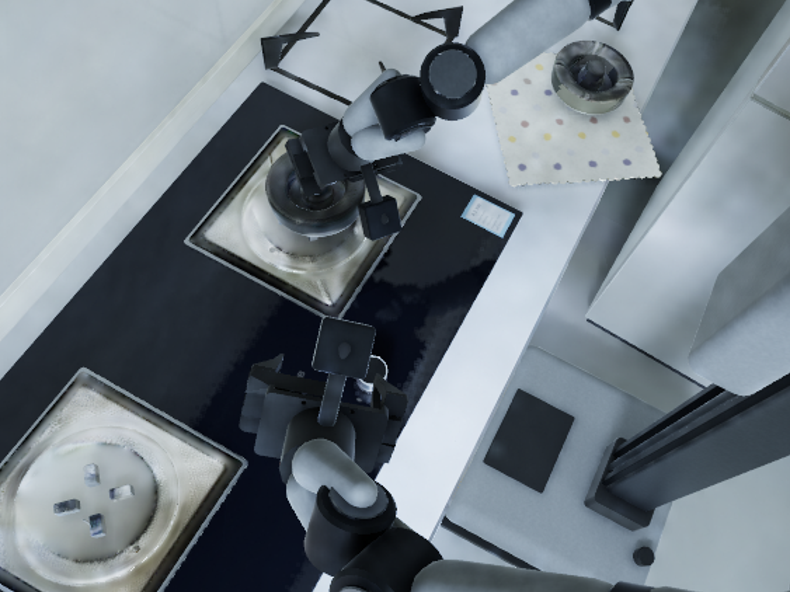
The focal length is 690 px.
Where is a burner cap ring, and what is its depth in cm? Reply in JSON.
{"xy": [591, 82], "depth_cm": 105.5}
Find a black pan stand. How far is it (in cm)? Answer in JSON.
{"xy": [271, 42], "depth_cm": 98.4}
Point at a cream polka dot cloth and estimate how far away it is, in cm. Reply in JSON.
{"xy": [539, 157], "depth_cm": 102.0}
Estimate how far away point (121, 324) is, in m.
0.82
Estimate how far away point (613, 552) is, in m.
1.50
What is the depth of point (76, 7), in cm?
69.0
